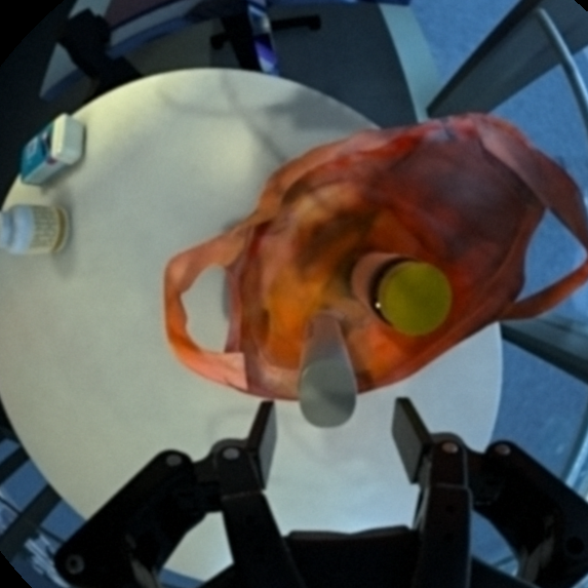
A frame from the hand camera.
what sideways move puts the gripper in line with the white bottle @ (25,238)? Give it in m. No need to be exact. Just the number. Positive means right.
-0.31

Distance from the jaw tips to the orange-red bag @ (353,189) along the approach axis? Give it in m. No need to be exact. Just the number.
0.13

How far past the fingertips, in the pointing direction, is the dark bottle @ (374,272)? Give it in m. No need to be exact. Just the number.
0.05

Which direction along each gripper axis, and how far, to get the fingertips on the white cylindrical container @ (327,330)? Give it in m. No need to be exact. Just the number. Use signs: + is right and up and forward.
(0.00, 0.02, 0.07)

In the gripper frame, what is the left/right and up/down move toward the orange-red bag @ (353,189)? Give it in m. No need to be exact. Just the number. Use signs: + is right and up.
(0.02, 0.13)

